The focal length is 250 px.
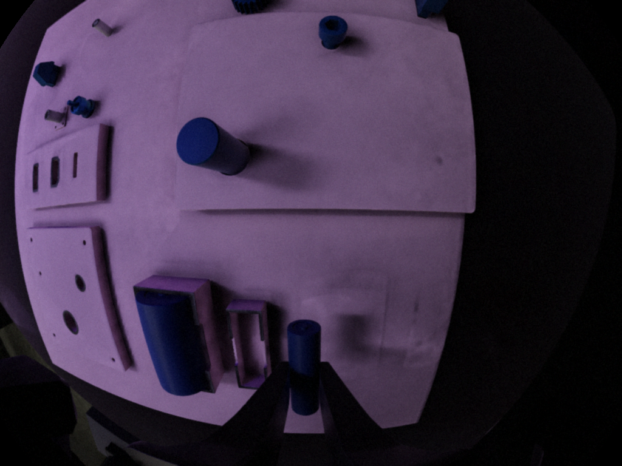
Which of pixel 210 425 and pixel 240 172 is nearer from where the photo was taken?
pixel 240 172

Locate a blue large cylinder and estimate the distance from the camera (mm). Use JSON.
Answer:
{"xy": [174, 363], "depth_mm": 101}

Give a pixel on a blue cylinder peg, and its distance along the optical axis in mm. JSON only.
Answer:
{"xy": [232, 155], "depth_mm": 86}

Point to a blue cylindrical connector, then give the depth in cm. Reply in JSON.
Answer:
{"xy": [85, 105], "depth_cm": 10.1}

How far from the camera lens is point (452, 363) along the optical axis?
0.145 meters

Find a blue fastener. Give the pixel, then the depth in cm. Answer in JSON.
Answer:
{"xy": [333, 28], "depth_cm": 8.6}

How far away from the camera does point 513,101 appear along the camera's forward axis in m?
0.117

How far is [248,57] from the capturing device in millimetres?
97

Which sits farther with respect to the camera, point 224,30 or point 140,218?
point 140,218

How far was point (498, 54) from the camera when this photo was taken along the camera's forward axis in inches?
4.38

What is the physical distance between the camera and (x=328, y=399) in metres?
0.075

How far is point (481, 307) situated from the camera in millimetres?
138

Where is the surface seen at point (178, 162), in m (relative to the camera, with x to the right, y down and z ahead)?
(-0.063, -0.034, 0.105)

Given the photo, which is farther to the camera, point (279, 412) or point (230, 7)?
point (230, 7)

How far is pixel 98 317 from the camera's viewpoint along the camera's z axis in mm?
123

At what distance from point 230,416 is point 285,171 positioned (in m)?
0.175

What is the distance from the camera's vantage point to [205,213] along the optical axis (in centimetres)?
12.2

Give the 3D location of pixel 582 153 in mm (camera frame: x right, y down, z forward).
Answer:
(247, -73, 120)

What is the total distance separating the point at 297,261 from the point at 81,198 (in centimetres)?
14.5

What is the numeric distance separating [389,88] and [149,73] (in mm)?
140

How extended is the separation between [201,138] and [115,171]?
0.100m
